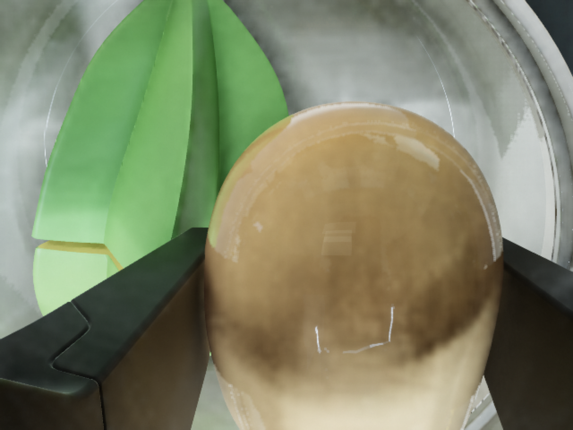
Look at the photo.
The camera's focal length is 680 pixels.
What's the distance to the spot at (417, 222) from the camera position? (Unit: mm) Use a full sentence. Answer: In camera coordinates, the spot at (417, 222) has a depth of 77 millimeters.
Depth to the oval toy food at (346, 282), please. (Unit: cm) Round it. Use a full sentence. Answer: The oval toy food at (346, 282) lies at roughly 8 centimeters from the camera.
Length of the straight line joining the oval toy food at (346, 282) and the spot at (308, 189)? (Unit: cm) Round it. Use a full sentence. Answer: The distance from the oval toy food at (346, 282) to the spot at (308, 189) is 1 centimeter.
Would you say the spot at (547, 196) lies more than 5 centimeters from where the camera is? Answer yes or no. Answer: Yes
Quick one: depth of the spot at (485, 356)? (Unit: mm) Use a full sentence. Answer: Along the camera's viewing axis, the spot at (485, 356) is 90 millimeters out.
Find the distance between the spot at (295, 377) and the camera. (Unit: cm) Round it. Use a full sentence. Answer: The spot at (295, 377) has a depth from the camera of 8 centimeters.
